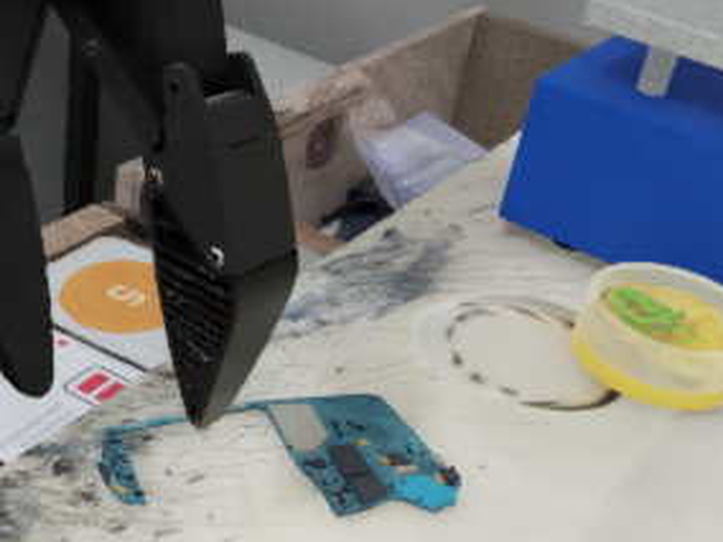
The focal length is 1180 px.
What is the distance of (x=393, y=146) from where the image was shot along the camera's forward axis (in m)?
0.974

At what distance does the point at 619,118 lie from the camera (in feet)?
1.650

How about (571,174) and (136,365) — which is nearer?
(571,174)

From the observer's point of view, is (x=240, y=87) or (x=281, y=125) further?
(x=281, y=125)

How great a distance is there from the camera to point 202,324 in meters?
0.297

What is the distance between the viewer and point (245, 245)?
286 mm

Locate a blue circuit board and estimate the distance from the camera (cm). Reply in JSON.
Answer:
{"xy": [365, 477], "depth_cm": 38.0}

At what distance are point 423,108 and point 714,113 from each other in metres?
0.562

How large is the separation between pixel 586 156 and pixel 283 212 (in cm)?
24.8

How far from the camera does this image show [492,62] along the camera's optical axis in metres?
1.090

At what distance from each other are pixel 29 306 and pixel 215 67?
10.7 centimetres

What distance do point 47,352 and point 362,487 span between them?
0.109 metres

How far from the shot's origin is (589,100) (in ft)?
1.665

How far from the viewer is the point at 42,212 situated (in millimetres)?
1101

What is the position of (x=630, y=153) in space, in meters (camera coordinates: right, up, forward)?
(0.110, 0.047, 0.506)

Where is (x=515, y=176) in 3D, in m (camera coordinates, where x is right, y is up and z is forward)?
(0.067, 0.041, 0.537)

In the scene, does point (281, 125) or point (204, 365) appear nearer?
point (204, 365)

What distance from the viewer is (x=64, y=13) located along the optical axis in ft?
0.948
